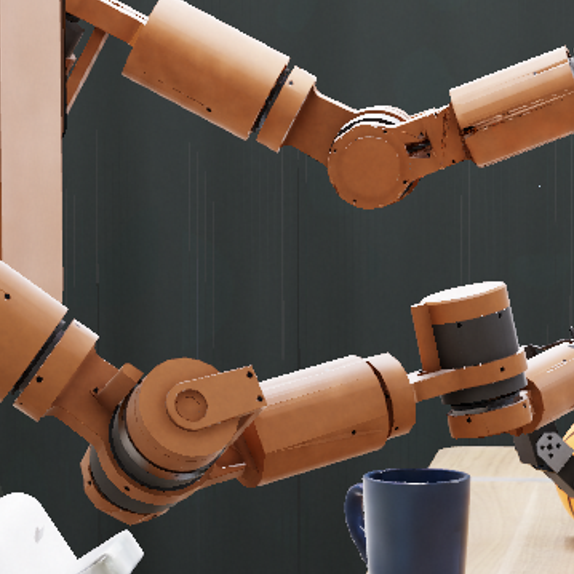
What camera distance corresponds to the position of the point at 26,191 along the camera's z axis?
3617mm

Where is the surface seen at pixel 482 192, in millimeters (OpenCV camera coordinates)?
(237, -115, 5602)

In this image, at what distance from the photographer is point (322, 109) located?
13.178ft

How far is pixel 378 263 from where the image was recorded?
5618mm

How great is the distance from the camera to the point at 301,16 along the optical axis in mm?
5605

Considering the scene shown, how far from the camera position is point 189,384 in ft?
10.542

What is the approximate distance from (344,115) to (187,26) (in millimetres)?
157

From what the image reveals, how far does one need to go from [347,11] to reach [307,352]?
1.382 feet

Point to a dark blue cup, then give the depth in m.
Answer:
[418, 502], 3.565 m

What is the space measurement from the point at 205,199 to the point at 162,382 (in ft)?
7.998

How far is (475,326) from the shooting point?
3415mm

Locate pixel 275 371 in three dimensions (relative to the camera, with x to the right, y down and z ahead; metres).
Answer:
(-0.014, 0.104, 5.653)

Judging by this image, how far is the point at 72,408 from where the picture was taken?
3.254m

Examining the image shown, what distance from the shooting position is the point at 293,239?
18.492 ft
